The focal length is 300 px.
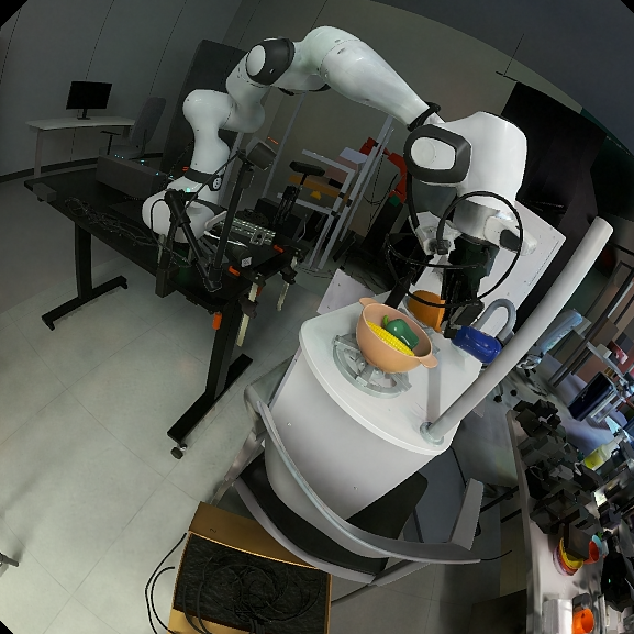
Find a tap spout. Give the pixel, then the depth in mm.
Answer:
[512, 317], 564 mm

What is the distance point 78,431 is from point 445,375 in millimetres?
1294

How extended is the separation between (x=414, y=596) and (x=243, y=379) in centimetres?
131.1

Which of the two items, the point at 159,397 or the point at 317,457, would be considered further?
the point at 159,397

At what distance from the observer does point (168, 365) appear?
135.2 centimetres

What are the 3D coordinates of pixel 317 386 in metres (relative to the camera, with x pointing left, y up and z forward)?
(0.000, -0.124, 0.531)

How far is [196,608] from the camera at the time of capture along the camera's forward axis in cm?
43.7

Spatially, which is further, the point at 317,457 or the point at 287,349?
the point at 287,349

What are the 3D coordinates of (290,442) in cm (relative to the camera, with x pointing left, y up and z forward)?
(5.8, -27.2, 61.8)

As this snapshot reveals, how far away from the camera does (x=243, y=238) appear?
3.212ft

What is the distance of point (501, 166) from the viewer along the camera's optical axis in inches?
11.82

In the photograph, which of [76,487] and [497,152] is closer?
[497,152]

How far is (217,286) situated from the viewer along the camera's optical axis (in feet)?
1.843

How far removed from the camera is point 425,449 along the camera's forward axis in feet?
1.201

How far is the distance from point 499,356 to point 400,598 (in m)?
1.188

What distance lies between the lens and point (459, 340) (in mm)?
470

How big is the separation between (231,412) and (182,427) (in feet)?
0.914

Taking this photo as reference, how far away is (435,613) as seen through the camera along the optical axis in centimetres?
75.2
